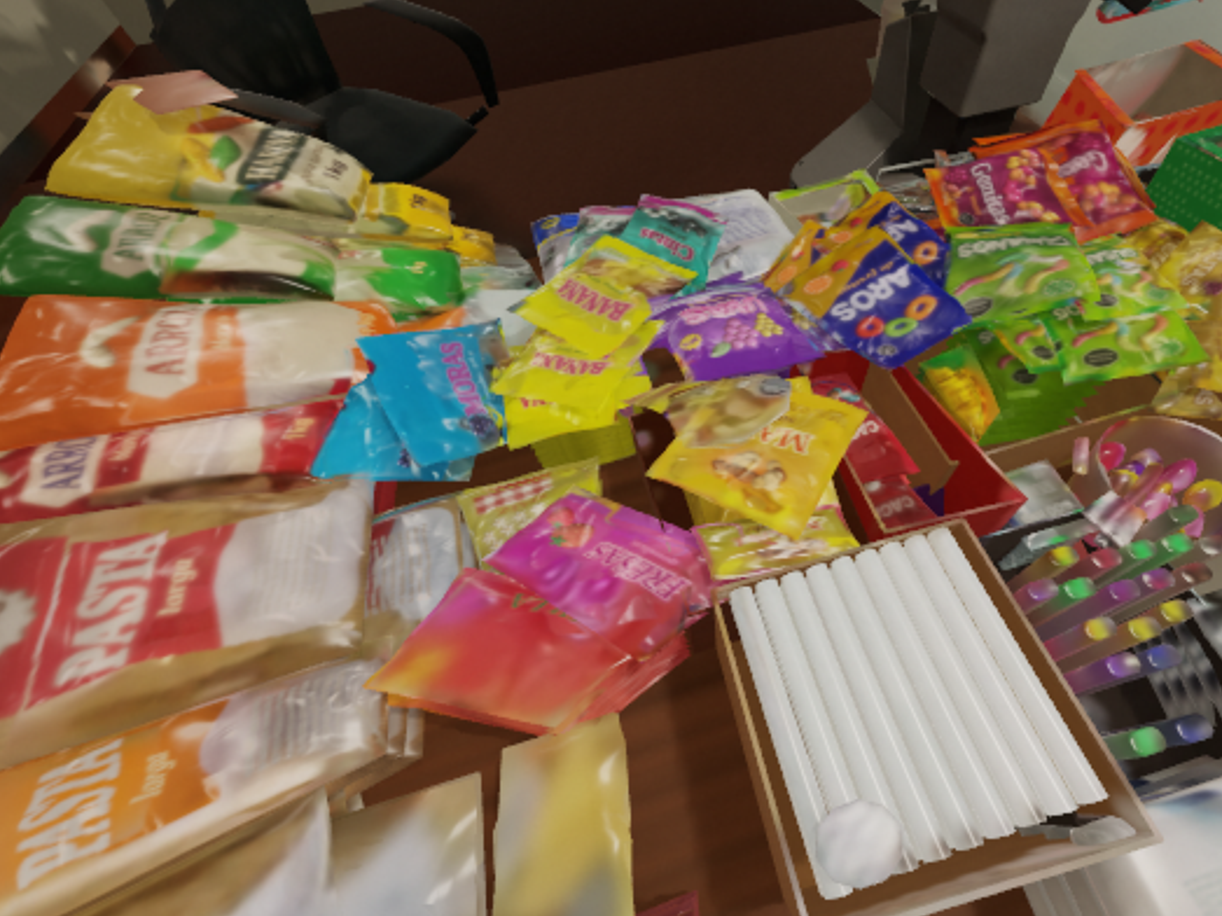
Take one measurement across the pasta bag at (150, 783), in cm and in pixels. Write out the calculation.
Physical span ≈ 8.5 cm
Endpoints: (124, 729), (184, 852)
Span in pixels = √((184 − 124)² + (852 − 729)²) = 137 px
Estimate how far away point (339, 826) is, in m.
0.338
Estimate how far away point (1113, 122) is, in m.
0.581
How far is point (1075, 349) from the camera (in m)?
0.426
